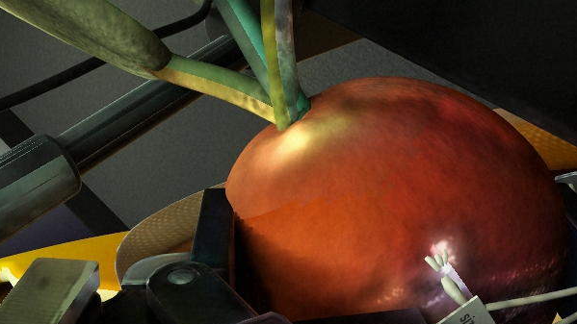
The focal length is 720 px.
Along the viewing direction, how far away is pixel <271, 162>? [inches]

5.7 in.

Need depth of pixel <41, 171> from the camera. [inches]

8.5 in.

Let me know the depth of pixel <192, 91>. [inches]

10.0 in.

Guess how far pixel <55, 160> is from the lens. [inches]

8.6 in.

